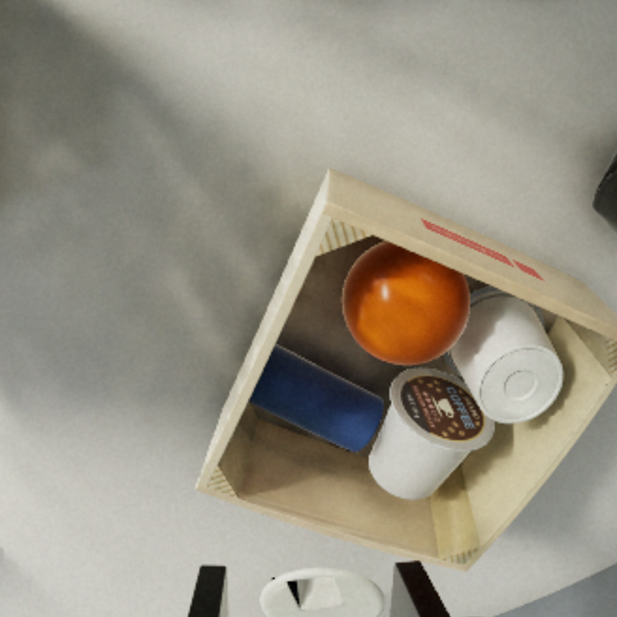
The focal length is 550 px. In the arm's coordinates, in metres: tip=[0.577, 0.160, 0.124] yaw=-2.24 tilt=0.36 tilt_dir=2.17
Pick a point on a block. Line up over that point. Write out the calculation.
Block: pixel (343, 424)
Where the gripper would land: (324, 399)
Error right in the image ~ 0.009 m
Error up in the image ~ -0.011 m
Image right, in the arm's axes = (cos(yaw), sin(yaw)) = (cos(-2.24), sin(-2.24)) = (-0.620, -0.784)
Image up, in the arm's axes = (-sin(yaw), cos(yaw)) = (0.784, -0.620)
Move = error right * image right + error up * image up = 0.009 * (-0.620, -0.784) + (-0.011) * (0.784, -0.620) = (-0.014, 0.000) m
Target = tip + move = (0.577, 0.160) + (-0.014, 0.000) = (0.563, 0.160) m
Length of the move = sqrt((-0.014)**2 + 0.000**2) = 0.014 m
Lined up already (within 0.02 m)? 0.014 < 0.02, so yes
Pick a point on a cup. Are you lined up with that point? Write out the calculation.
Cup: pixel (450, 418)
Where the gripper would land: (324, 399)
Error right in the image ~ 0.054 m
Error up in the image ~ -0.004 m
Image right, in the arm's axes = (cos(yaw), sin(yaw)) = (cos(-2.24), sin(-2.24)) = (-0.620, -0.784)
Image up, in the arm's axes = (-sin(yaw), cos(yaw)) = (0.784, -0.620)
Move = error right * image right + error up * image up = 0.054 * (-0.620, -0.784) + (-0.004) * (0.784, -0.620) = (-0.037, -0.040) m
Target = tip + move = (0.577, 0.160) + (-0.037, -0.040) = (0.540, 0.120) m
Length of the move = sqrt((-0.037)**2 + (-0.040)**2) = 0.054 m
Lined up (within 0.02 m)? 0.054 >= 0.02, so no
